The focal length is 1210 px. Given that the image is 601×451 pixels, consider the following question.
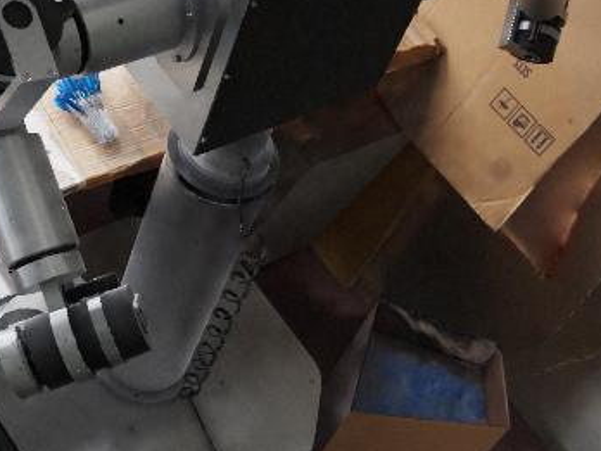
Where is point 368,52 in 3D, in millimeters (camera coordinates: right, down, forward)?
(89, -225, 1584)

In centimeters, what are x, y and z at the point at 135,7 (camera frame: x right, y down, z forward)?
(-17.3, -22.8, 128.5)

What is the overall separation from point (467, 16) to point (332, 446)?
86.6 cm

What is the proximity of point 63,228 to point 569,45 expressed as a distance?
123.3 centimetres

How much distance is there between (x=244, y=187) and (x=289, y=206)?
741 mm

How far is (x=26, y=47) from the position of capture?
1168mm

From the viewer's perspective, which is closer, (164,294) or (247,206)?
(247,206)

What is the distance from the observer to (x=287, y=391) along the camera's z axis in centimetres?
223.3

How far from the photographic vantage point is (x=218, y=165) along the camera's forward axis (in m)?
1.69

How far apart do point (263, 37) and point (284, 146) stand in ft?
3.02

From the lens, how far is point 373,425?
2.28 m

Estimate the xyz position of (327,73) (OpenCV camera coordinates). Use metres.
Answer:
(0.035, -0.194, 1.556)

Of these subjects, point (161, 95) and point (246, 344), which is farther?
point (246, 344)

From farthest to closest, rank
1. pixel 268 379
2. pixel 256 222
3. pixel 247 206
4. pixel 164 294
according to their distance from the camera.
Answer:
pixel 256 222 > pixel 268 379 > pixel 164 294 > pixel 247 206

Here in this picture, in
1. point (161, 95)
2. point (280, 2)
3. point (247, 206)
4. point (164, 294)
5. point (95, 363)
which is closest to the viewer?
point (95, 363)

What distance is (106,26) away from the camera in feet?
4.15

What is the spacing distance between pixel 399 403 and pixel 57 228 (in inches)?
50.35

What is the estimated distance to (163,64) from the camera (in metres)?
1.41

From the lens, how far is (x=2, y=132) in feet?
4.19

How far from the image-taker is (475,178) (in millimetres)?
2311

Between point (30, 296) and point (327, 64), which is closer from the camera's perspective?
point (30, 296)

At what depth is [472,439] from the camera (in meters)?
2.35

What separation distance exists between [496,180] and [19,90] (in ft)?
4.22
